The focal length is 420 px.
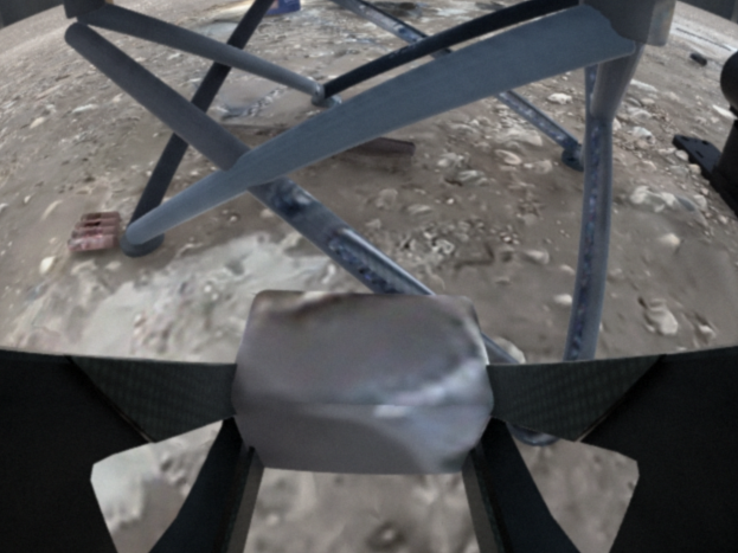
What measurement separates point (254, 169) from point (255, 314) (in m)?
0.096

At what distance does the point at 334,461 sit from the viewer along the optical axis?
0.245ft

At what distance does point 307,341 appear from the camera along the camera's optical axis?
7.2 cm

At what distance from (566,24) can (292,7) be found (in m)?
0.966

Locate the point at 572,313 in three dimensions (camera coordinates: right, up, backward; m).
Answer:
(0.095, -0.017, -0.180)

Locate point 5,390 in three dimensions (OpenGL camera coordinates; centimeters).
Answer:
(-2.4, -0.8, -2.0)

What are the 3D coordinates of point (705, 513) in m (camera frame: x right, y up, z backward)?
(0.025, -0.018, -0.021)

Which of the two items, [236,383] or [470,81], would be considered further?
[470,81]

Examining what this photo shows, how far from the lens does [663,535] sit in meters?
0.025

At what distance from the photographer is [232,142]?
6.47 inches

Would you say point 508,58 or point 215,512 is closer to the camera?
point 215,512

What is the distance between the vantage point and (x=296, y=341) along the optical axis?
72 millimetres

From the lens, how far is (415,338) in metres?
0.074

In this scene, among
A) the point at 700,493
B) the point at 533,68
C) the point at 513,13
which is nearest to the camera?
the point at 700,493

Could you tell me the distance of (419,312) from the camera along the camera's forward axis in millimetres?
79

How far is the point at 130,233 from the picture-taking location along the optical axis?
0.802ft

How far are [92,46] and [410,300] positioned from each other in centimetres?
20.9

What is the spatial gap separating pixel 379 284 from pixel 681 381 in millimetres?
141

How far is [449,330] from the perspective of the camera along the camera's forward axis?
0.247 feet

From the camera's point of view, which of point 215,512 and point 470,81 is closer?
point 215,512

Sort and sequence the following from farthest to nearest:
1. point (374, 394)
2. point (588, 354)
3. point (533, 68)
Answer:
point (588, 354) → point (533, 68) → point (374, 394)

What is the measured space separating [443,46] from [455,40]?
13mm

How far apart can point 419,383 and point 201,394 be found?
0.110 ft
